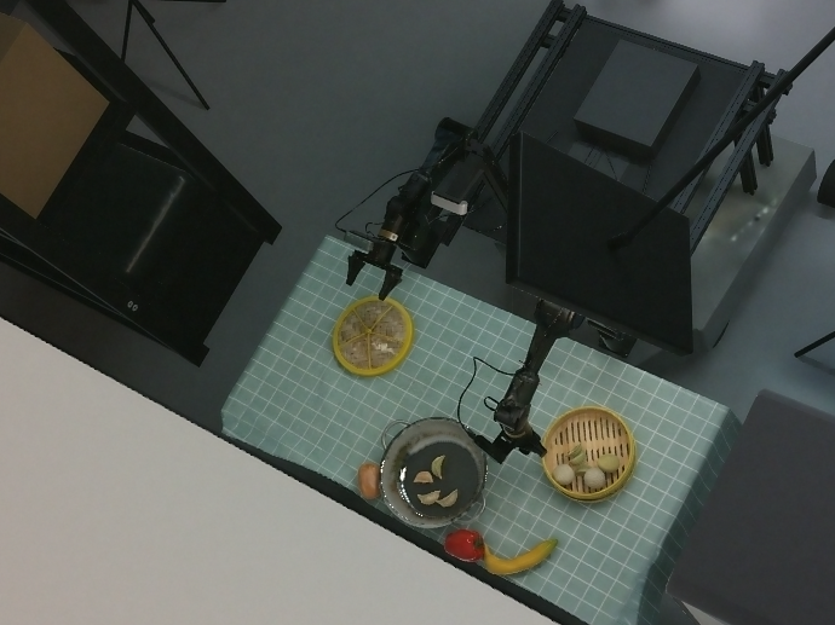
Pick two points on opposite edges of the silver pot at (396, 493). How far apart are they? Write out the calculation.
Physical size ≈ 27.7 cm
Edge pixels: (433, 417), (433, 528)
Size in the image = 528 - 417 = 111 px
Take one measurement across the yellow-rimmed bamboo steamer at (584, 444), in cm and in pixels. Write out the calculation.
Physical size ≈ 23.1 cm
Edge pixels: (567, 411), (611, 497)
Size in the image = sqrt((611 - 567)^2 + (497 - 411)^2) = 97 px
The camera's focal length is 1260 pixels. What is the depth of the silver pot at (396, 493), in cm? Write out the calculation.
Distance from the camera = focal length * physical size / size in the image = 1260 * 27.7 / 111 = 314.4 cm
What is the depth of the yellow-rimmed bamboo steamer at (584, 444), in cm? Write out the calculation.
Distance from the camera = focal length * physical size / size in the image = 1260 * 23.1 / 97 = 300.1 cm
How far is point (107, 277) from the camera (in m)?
3.772
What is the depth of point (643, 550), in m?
2.872
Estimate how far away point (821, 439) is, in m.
2.139
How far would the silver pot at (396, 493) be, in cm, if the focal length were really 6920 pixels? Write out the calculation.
Distance from the camera = focal length * physical size / size in the image = 6920 * 27.7 / 111 = 1726.9 cm
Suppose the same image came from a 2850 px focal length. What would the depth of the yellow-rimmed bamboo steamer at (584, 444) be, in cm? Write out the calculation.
Distance from the camera = focal length * physical size / size in the image = 2850 * 23.1 / 97 = 678.7 cm
